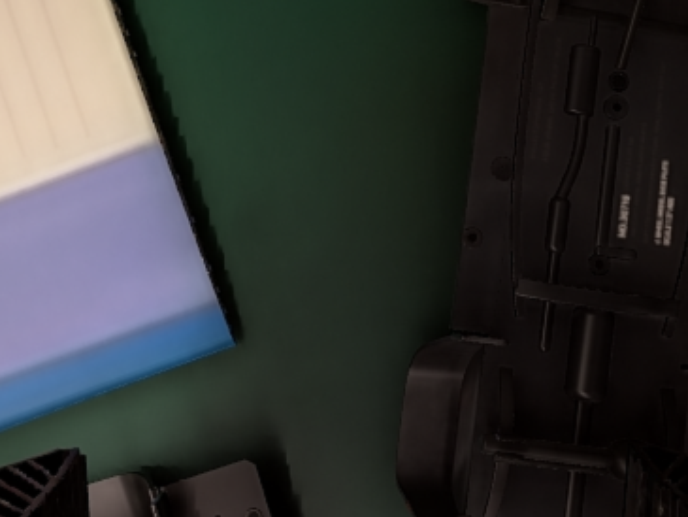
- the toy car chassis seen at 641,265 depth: 22.8 cm
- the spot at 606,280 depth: 22.6 cm
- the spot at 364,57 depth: 25.1 cm
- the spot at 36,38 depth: 24.1 cm
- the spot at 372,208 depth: 25.0 cm
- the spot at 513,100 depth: 22.7 cm
